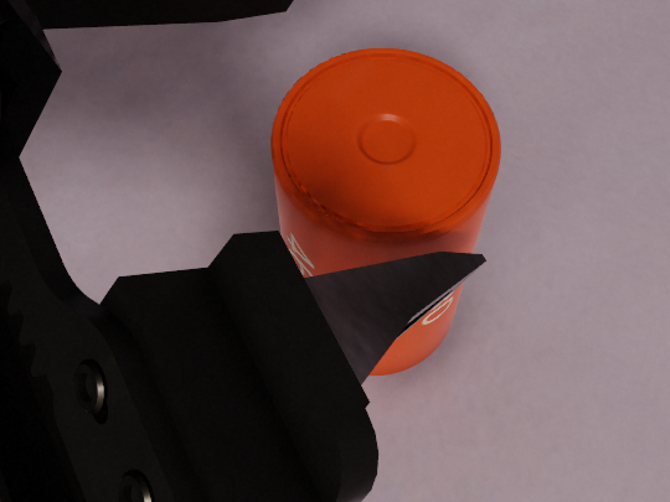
The z-distance from the camera to the point at (539, 267) is 0.255 m.
The point at (627, 481) sits 0.228 m from the camera.
From the lens, the point at (645, 202) is about 0.265 m away.
